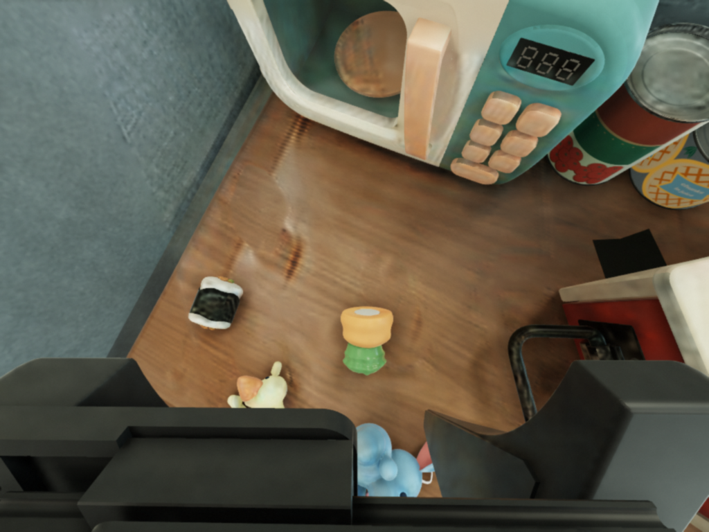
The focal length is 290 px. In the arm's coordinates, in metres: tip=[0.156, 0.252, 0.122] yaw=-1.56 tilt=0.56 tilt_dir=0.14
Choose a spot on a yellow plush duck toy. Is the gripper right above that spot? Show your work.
Yellow plush duck toy: at (261, 395)
Spot straight below the gripper: (366, 379)
Error right in the picture ≈ -0.076 m
Error up in the picture ≈ -0.007 m
Picture right, in the arm's axes = (cos(yaw), sin(yaw)) = (cos(-1.56), sin(-1.56)) = (0.011, -1.000)
Picture up, in the arm's axes = (-sin(yaw), cos(yaw)) = (1.000, 0.011)
Move = error right × picture right + error up × picture up = -0.076 × (0.011, -1.000) + (-0.007) × (1.000, 0.011) = (-0.008, 0.076) m
Target = tip + move = (0.156, 0.252) + (-0.008, 0.076) = (0.148, 0.328) m
Length of the move = √((-0.008)² + 0.076²) = 0.076 m
Lined up (within 0.02 m)? 0.076 ≥ 0.02, so no
